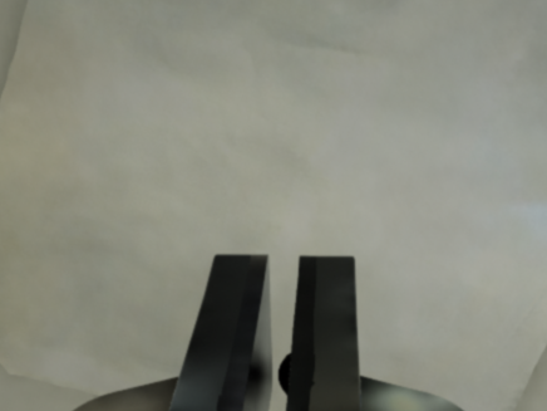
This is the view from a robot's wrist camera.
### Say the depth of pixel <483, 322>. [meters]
0.272 m

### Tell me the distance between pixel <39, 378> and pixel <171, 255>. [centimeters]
5.9 cm

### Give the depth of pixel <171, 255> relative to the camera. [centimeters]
27.0 cm

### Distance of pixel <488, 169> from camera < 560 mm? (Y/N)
Y

